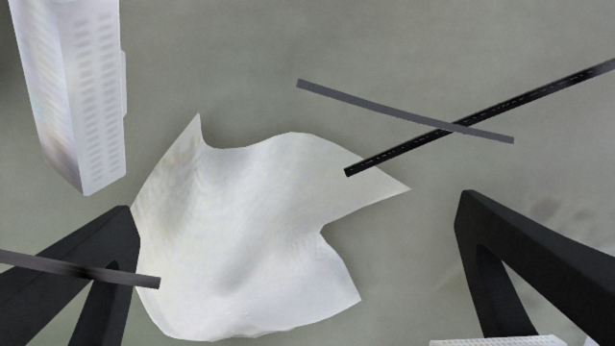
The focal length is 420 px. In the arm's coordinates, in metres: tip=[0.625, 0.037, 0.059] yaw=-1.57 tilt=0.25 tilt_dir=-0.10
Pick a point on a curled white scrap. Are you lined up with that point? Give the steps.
Curled white scrap: at (262, 240)
Spot straight below the gripper: (295, 189)
Gap right in the image ~ -0.011 m
Gap up in the image ~ -0.013 m
Image right, in the arm's axes = (cos(yaw), sin(yaw)) = (cos(-1.57), sin(-1.57)) = (0.001, -1.000)
Image up, in the arm's axes = (-sin(yaw), cos(yaw)) = (1.000, 0.001)
Move = gap right * image right + gap up * image up = -0.011 * (0.001, -1.000) + (-0.013) * (1.000, 0.001) = (-0.013, 0.011) m
New position = tip + move = (0.625, 0.037) + (-0.013, 0.011) = (0.612, 0.048) m
Distance to move = sqrt((-0.013)**2 + 0.011**2) = 0.017 m
Lined up (within 0.02 m)? 0.017 < 0.02, so yes
